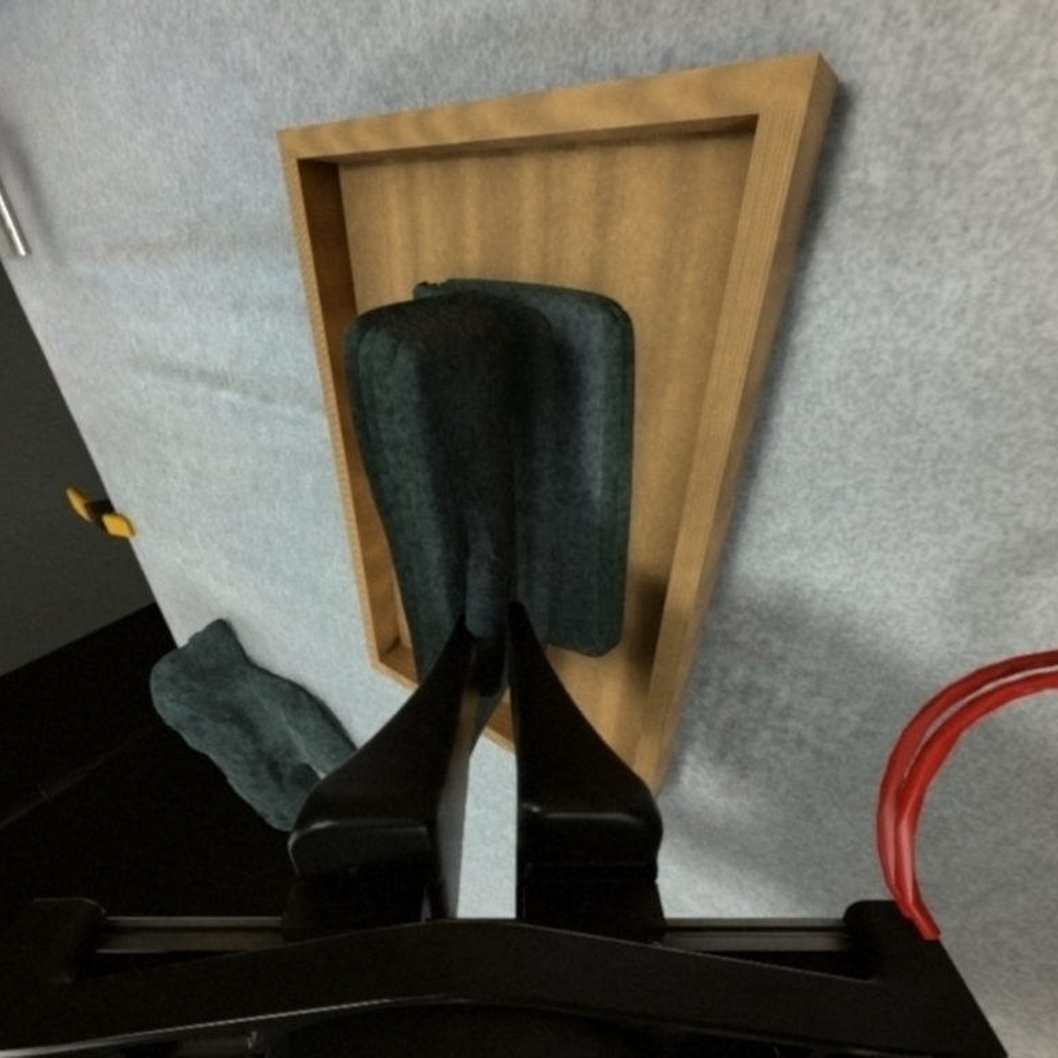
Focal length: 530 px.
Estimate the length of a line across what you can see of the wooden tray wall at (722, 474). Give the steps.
Real span ≈ 21.6 cm
Edges: (659, 790), (795, 110)
Span in the image = √((795 - 659)² + (790 - 110)²) = 693 px
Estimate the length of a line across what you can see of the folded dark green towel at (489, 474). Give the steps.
Real span ≈ 15.2 cm
Edges: (489, 279), (489, 720)
Span in the image = 720 - 279 = 441 px
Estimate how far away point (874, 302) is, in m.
0.123
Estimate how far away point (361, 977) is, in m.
0.062
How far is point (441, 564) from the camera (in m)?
0.132
